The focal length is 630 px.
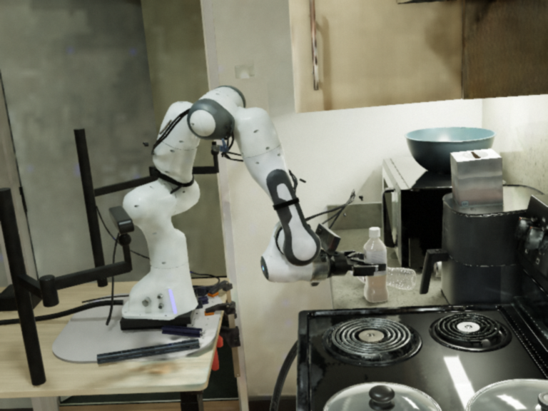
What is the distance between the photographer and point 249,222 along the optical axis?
2526 mm

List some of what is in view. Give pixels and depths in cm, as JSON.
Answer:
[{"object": "box", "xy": [474, 191], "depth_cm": 164.9}, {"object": "oven door handle", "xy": [276, 397], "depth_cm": 141.7}, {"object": "empty clear plastic bottle", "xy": [395, 279], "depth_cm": 187.6}]

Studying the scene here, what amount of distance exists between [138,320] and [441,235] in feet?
3.129

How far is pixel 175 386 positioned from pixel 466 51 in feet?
3.505

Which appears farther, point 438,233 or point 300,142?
point 300,142

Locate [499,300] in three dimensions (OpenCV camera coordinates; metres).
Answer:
(0.588, 0.249, 1.645)

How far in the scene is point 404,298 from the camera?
6.023 feet

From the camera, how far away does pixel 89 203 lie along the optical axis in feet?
6.906

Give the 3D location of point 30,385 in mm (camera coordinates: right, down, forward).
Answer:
(-615, 455, 1591)

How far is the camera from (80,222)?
297.6 cm

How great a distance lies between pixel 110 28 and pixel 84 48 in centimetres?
18.4

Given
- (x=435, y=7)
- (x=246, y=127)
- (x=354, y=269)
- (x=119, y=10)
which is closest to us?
(x=435, y=7)

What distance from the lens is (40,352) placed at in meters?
1.572

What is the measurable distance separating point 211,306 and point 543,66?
3.714 ft

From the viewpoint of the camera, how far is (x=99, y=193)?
2.130 metres

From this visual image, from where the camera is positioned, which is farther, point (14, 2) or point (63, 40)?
point (63, 40)

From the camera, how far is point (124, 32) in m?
3.054

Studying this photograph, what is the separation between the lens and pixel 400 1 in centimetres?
133.4
